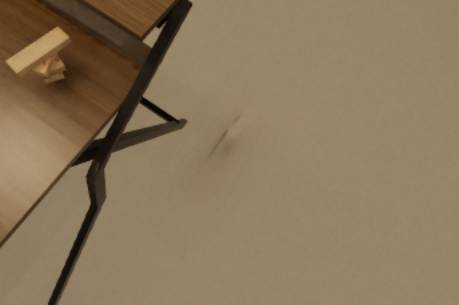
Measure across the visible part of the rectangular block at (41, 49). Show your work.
Real span ≈ 9.5 cm
Edge pixels: (12, 69), (66, 33)
Span in the image = √((66 − 12)² + (69 − 33)²) = 65 px
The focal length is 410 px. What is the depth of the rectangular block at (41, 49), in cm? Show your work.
Distance from the camera = focal length × real span ÷ span in the image = 410 × 9.5 ÷ 65 = 59.9 cm
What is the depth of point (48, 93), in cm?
69.4
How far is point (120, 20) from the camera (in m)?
0.62
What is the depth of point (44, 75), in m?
0.63
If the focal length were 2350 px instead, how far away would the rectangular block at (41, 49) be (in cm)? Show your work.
Distance from the camera = focal length × real span ÷ span in the image = 2350 × 9.5 ÷ 65 = 343.5 cm
